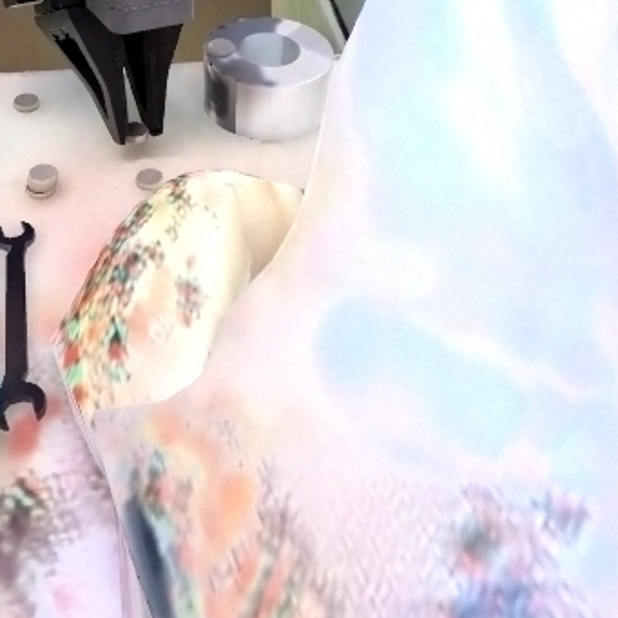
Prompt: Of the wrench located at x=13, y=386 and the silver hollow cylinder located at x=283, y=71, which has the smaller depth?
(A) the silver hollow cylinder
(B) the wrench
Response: B

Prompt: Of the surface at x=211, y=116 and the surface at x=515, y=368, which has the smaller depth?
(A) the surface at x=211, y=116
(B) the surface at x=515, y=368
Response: B

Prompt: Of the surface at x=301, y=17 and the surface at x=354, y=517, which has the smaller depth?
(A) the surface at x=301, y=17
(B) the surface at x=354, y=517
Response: B

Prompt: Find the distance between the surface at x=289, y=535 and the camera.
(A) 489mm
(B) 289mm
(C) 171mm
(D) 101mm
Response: B

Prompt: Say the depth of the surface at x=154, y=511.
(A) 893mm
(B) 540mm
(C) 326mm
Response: C

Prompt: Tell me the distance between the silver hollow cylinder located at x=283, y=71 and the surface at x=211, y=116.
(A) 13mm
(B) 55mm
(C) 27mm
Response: B

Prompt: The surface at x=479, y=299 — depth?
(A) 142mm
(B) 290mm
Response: B

